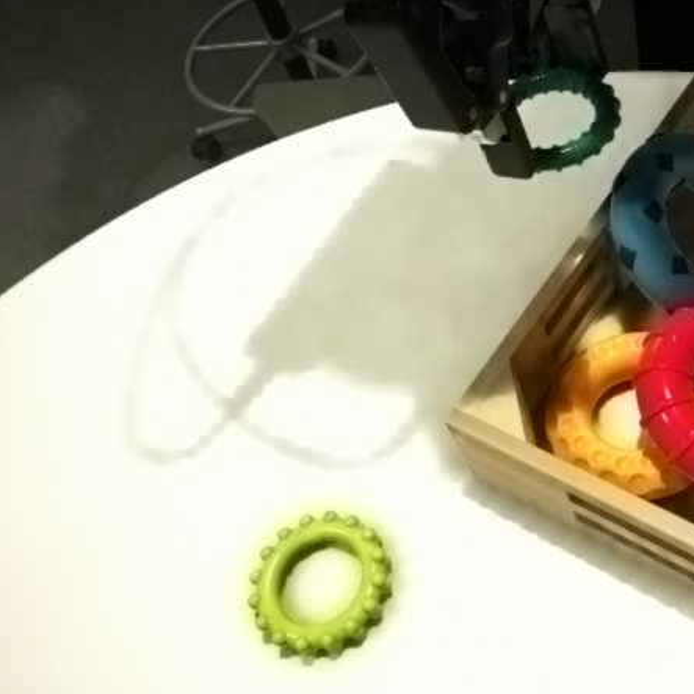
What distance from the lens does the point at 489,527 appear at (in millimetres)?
411

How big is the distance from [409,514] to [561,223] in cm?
19.2

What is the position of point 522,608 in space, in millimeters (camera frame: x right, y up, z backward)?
(78, -117, -383)

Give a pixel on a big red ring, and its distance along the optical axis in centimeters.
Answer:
(668, 347), 36.4 centimeters

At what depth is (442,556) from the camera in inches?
16.22

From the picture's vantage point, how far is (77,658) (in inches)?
17.85

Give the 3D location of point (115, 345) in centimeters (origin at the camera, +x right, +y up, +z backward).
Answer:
(-13.3, 0.0, -56.8)

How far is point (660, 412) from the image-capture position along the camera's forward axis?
1.155 feet

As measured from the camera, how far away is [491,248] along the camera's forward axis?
508 mm

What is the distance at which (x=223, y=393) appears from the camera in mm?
516

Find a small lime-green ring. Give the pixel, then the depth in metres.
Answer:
[282, 633], 0.405 metres

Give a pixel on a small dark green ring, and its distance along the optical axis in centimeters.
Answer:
[547,160], 37.8 centimeters

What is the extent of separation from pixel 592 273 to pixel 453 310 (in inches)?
3.52

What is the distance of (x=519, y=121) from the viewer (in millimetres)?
362

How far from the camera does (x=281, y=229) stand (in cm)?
57.7
